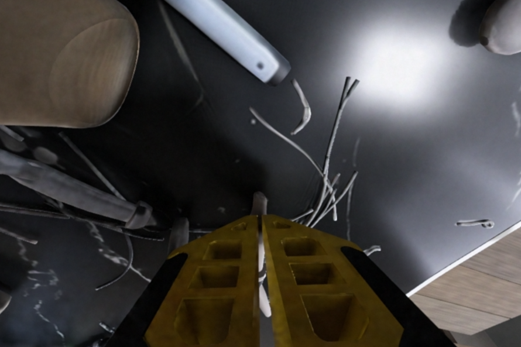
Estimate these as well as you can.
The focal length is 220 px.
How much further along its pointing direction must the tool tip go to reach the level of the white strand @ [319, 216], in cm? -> 0.8 cm.
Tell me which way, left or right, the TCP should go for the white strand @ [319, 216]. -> Right, as far as I can tell.
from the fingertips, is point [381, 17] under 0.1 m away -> Yes.
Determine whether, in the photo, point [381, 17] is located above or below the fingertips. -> Point [381, 17] appears above the fingertips in the photo.
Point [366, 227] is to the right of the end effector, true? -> Yes.
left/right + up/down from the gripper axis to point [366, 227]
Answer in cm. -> Go 5.5 cm right and 1.4 cm down.
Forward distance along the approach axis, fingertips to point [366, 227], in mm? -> Roughly 11 mm.
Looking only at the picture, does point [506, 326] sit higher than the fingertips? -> No.
